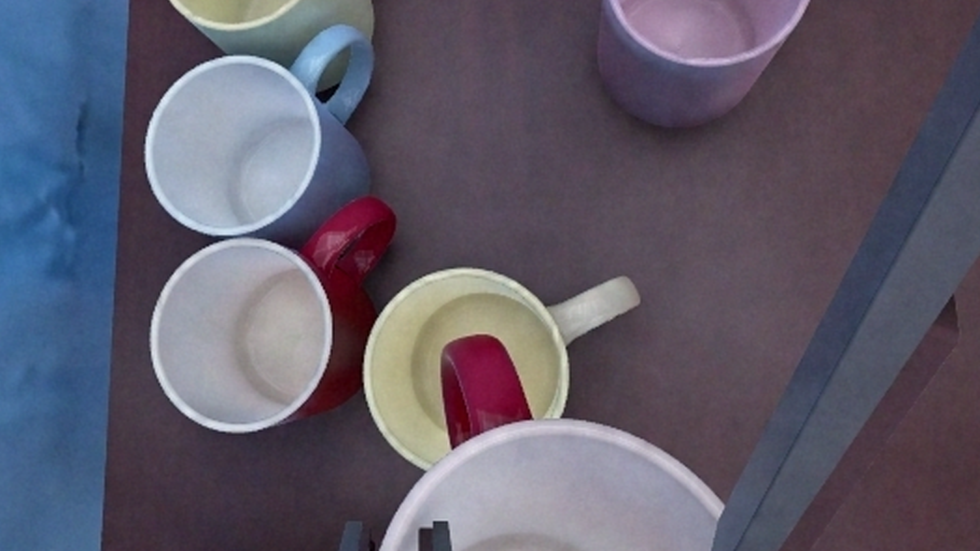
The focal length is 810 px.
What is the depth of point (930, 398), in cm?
37.7
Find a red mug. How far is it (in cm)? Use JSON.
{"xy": [254, 368], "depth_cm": 42.5}
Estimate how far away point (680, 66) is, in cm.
33.1
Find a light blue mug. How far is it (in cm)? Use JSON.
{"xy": [256, 137], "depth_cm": 44.6}
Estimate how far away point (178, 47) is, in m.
0.476
